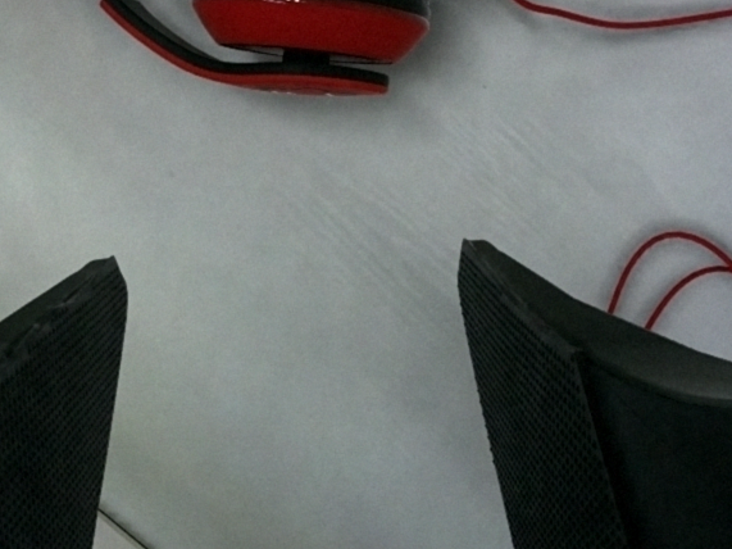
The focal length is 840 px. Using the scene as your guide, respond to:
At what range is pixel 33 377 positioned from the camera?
105 millimetres

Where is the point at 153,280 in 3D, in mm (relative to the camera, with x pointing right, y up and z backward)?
(-102, -3, -395)

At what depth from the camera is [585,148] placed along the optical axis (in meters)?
0.37

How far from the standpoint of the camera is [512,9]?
1.155 feet

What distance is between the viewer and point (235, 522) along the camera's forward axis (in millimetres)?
429

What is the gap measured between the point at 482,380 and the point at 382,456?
0.28 metres

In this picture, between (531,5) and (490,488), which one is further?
(490,488)

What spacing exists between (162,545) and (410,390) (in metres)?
0.16

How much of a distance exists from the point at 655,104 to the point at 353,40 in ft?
0.48

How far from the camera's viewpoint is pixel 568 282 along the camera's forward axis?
38.3cm

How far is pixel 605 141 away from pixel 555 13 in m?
0.07

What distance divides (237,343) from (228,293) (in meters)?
0.03

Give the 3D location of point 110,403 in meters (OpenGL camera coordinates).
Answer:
(-0.044, -0.022, -0.140)

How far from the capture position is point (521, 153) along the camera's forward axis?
0.37 meters

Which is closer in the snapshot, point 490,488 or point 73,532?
point 73,532

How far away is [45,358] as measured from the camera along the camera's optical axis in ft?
0.36

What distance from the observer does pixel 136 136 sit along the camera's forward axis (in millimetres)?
376

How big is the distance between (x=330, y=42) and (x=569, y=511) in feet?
0.70

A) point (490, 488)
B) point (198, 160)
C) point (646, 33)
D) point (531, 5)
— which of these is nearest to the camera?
point (531, 5)

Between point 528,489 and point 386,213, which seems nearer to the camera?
point 528,489

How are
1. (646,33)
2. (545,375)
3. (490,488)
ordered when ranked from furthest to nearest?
(490,488)
(646,33)
(545,375)

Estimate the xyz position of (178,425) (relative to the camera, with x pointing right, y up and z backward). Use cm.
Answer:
(-9.5, -7.6, -41.6)

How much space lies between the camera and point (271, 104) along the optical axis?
0.37 metres
